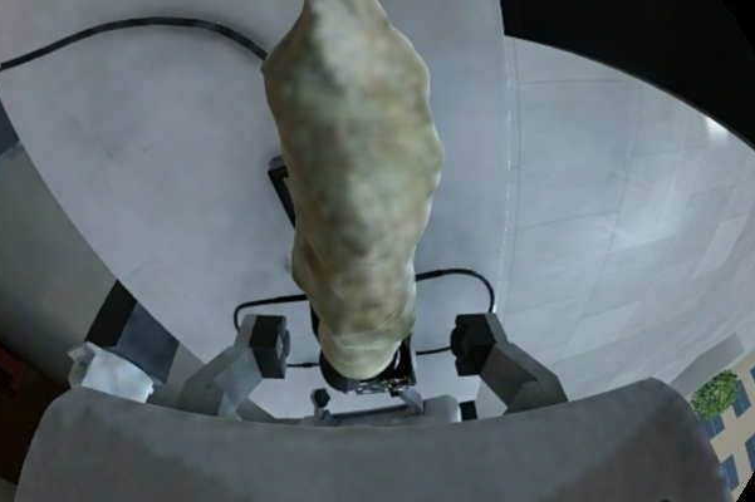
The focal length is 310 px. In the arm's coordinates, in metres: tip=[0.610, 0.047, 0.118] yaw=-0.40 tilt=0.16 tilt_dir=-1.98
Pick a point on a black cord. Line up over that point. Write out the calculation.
Black cord: at (148, 21)
Going straight down, the gripper lands at: (369, 272)
Gap right in the image ~ -0.118 m
Gap up in the image ~ 0.115 m
Image right, in the arm's axes = (cos(yaw), sin(yaw)) = (cos(-0.40), sin(-0.40)) = (0.921, -0.389)
Image up, in the arm's axes = (-sin(yaw), cos(yaw)) = (0.389, 0.921)
Move = gap right * image right + gap up * image up = -0.118 * (0.921, -0.389) + 0.115 * (0.389, 0.921) = (-0.064, 0.152) m
Target = tip + move = (0.610, 0.047) + (-0.064, 0.152) = (0.546, 0.199) m
Length of the move = sqrt((-0.064)**2 + 0.152**2) = 0.165 m
Lined up to begin with (within 0.02 m)? 0.165 >= 0.02, so no
